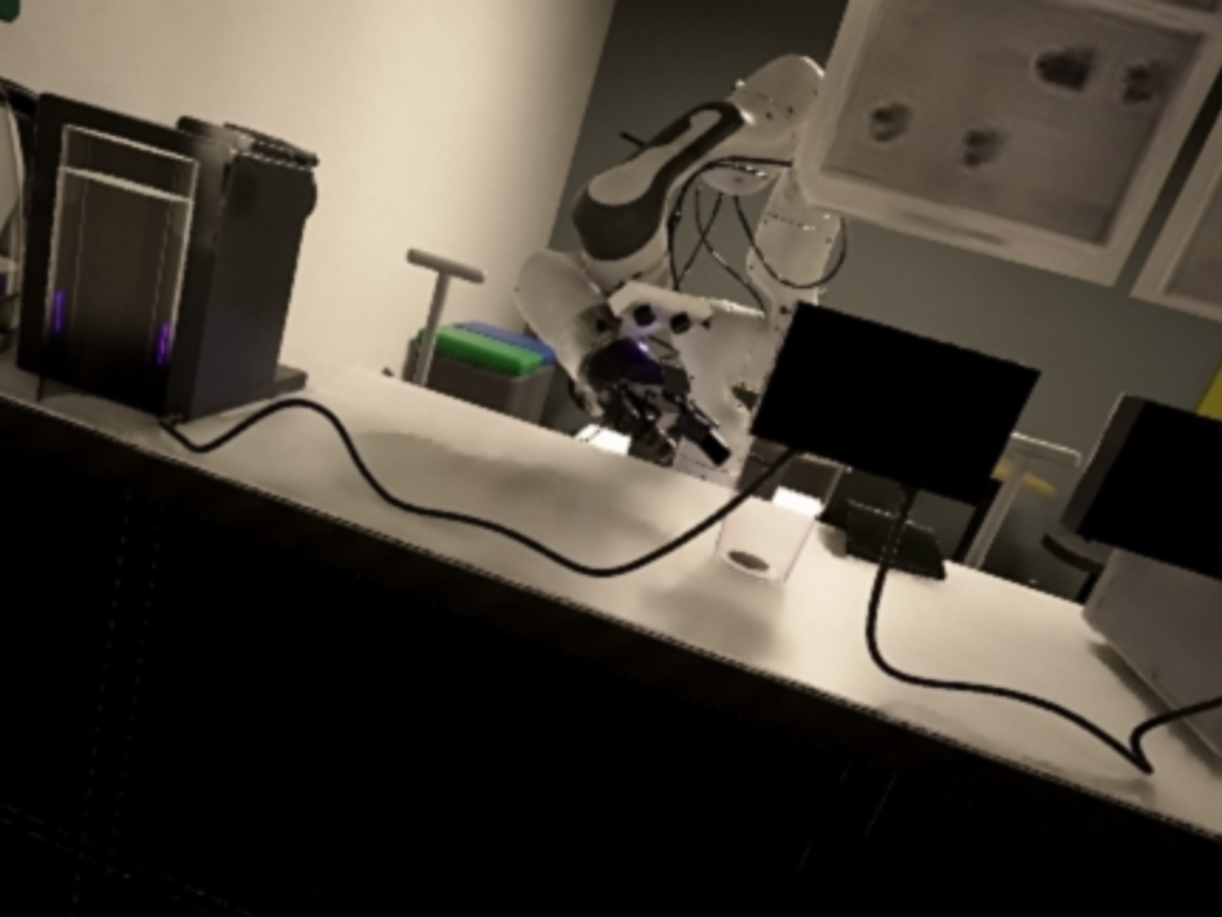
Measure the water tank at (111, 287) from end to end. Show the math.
Real size ≈ 22.2 cm
Edge pixels: (93, 427), (131, 141)
Size in pixels = √((131 - 93)² + (427 - 141)²) = 289 px
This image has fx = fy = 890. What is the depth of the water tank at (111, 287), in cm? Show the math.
Depth = focal length × real size / size in pixels = 890 × 22.2 / 289 = 68.4 cm
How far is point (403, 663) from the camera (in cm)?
71.1
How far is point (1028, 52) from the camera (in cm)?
50.0
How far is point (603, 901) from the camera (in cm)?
72.4
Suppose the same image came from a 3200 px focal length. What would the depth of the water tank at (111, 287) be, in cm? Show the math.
Depth = focal length × real size / size in pixels = 3200 × 22.2 / 289 = 245.8 cm
